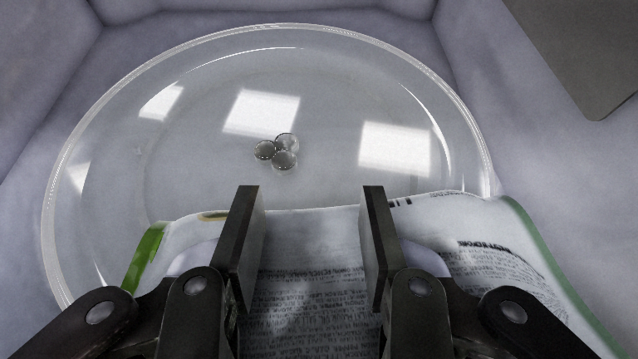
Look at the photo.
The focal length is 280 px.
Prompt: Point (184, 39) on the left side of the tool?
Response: yep

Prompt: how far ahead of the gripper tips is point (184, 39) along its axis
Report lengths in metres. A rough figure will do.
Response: 0.18m.

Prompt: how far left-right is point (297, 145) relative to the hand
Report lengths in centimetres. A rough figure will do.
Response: 1cm to the left or so.

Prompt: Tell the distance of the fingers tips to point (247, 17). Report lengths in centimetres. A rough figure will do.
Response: Around 21cm, I'd say.

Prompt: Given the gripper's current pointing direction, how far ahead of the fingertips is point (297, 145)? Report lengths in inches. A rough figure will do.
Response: Point (297, 145) is 3in ahead.

